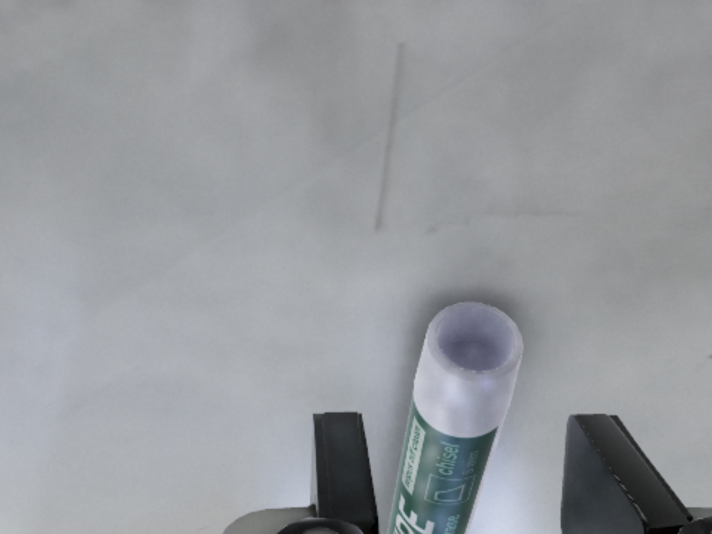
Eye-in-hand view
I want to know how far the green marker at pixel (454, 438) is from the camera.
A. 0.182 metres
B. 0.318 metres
A.
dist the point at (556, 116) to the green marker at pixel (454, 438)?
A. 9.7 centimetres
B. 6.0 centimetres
B.
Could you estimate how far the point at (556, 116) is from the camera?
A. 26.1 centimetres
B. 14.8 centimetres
B.
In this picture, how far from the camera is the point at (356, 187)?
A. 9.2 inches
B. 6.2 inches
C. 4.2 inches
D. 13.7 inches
B.
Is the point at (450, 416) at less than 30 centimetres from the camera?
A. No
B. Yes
B.
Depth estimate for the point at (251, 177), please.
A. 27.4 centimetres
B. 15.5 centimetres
B.
